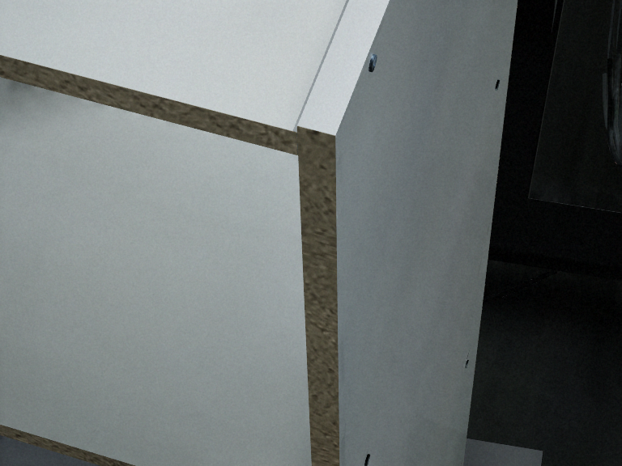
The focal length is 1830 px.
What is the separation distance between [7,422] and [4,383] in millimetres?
20

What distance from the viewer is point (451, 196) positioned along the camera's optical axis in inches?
34.76

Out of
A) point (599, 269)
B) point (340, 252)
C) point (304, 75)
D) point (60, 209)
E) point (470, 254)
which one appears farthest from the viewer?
point (599, 269)

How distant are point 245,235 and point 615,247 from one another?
1.19 metres

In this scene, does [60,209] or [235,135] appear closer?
[235,135]

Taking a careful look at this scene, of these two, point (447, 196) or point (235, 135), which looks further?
point (447, 196)

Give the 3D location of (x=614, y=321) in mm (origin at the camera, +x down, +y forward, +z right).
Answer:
(102, 2110, 349)

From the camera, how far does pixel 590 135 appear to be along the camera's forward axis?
88.64 inches

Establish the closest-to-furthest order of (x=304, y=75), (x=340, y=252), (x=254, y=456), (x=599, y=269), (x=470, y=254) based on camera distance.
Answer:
(x=304, y=75) < (x=340, y=252) < (x=254, y=456) < (x=470, y=254) < (x=599, y=269)

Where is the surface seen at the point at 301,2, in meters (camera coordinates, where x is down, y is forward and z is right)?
(-0.074, 0.586, -0.003)

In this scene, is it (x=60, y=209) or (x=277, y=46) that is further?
(x=60, y=209)

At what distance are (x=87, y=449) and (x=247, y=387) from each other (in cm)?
7.8

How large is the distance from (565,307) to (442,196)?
4.255 feet

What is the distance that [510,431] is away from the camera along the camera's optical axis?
2.04 meters

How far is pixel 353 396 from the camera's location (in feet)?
2.42

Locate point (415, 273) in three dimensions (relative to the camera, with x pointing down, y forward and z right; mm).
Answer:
(18, 827, 47)

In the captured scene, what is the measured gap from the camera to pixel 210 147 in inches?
36.12

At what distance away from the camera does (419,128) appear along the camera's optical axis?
0.72m

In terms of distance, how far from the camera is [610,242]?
2.02 meters

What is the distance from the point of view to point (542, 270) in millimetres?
2149

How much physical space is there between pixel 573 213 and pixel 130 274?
122.8cm

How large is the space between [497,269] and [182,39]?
159.7cm

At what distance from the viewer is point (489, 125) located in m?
0.96
